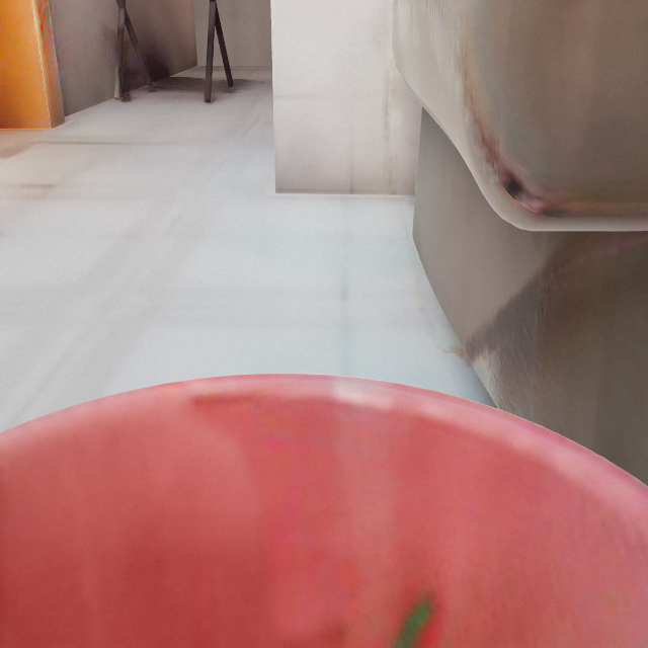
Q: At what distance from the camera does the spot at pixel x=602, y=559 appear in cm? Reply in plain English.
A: Depth: 22.9cm.
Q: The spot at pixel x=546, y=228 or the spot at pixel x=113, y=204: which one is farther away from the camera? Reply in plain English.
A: I think the spot at pixel x=113, y=204.
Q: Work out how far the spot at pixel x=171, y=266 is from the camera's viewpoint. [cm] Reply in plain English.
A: Around 106.8cm.
